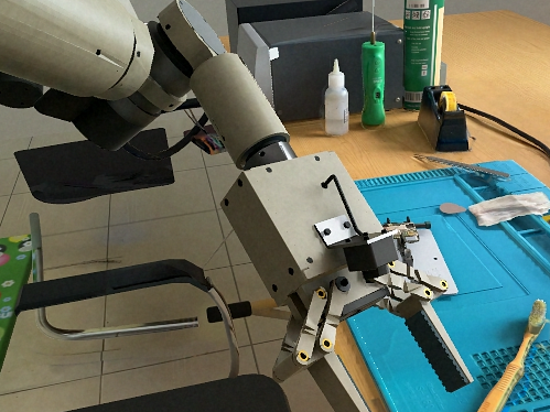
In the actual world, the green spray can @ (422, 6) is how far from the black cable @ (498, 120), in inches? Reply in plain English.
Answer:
Estimated: 8.4 inches.
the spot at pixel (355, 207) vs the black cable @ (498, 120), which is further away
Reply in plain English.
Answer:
The farther one is the black cable @ (498, 120).
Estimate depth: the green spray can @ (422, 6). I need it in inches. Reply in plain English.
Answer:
That's 37.9 inches.
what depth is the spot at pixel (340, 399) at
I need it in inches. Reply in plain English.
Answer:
Roughly 14.1 inches.
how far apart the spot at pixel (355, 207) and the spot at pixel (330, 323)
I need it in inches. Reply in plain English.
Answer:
They're about 3.6 inches apart.
